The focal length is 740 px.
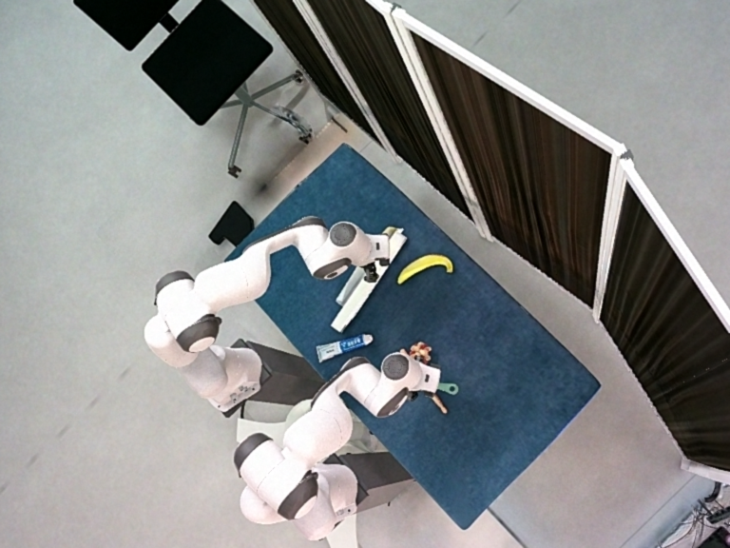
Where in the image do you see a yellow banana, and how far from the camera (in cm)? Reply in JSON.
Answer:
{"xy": [442, 260], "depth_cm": 234.4}

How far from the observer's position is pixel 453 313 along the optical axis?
2.326m

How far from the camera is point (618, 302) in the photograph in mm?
2162

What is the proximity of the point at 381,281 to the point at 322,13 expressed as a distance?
2.778 feet

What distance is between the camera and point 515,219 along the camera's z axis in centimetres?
240.8

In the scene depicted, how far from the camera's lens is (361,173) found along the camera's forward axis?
98.95 inches

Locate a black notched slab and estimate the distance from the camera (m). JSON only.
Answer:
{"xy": [233, 228], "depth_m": 3.384}

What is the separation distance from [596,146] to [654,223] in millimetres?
175

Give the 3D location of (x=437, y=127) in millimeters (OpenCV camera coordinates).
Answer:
(198, -397, 2007)

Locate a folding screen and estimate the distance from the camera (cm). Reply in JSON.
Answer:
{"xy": [585, 247], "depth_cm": 207.4}

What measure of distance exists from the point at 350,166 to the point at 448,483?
1087 millimetres

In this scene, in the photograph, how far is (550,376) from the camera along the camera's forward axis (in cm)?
220.8

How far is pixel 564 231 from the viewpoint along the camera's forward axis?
209.2cm

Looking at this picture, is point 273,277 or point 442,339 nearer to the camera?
point 442,339

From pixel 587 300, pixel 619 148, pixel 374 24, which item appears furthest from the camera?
pixel 587 300

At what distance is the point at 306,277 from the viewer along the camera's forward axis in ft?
8.158

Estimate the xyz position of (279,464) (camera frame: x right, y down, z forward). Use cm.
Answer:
(-18.9, 42.4, 164.1)

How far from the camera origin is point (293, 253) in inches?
99.15

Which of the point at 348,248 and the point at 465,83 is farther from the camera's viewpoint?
the point at 348,248

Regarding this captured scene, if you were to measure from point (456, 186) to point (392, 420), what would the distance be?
86.4cm
